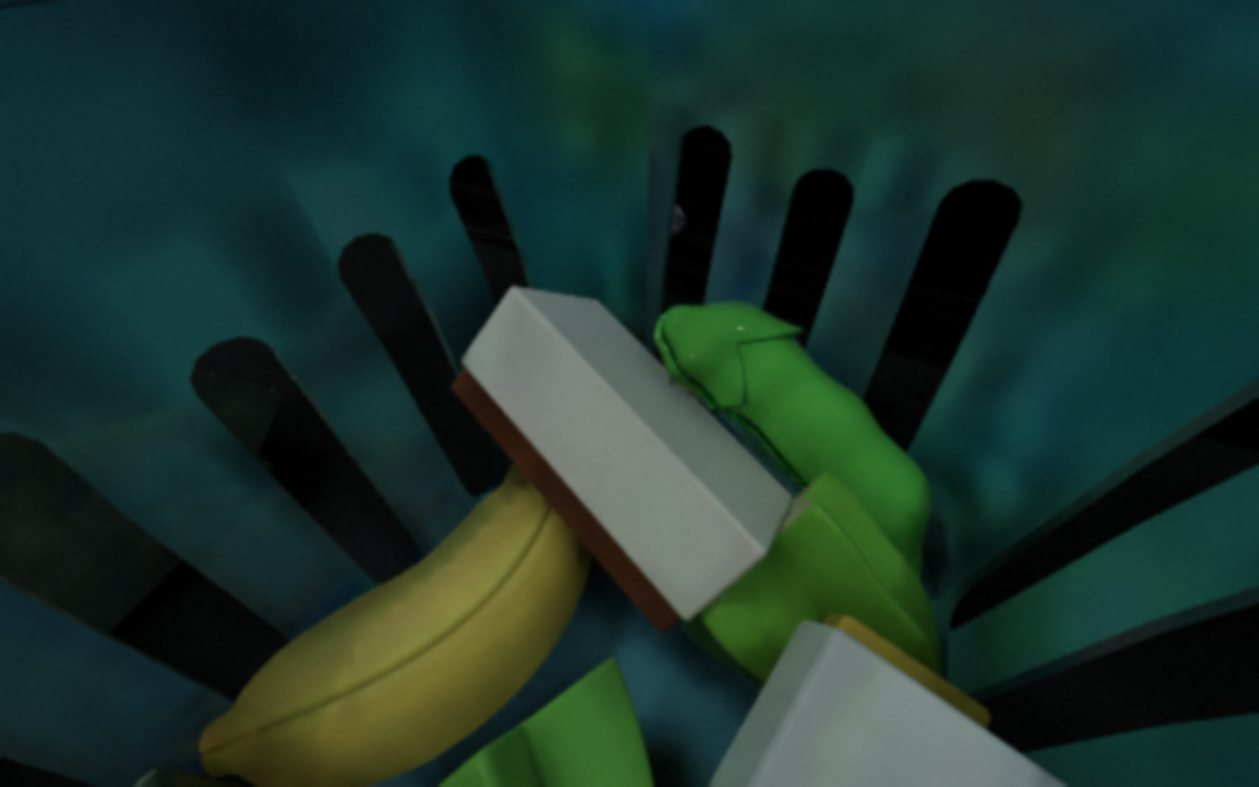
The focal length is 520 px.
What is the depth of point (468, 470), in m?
0.17
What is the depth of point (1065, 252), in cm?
10.0
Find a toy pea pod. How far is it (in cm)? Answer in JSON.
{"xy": [753, 441], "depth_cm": 13.1}
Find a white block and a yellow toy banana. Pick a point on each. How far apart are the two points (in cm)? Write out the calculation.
White block: pixel (640, 416), depth ≈ 9.6 cm
Yellow toy banana: pixel (338, 675), depth ≈ 9.2 cm
Gap in the image plane ≈ 7.0 cm
Depth gap = 9.6 − 9.2 = 0.4 cm
Straight-line distance = √(gap in the image plane² + depth gap²) = √(7.0² + 0.4²) = 7.0 cm
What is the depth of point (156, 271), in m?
0.08
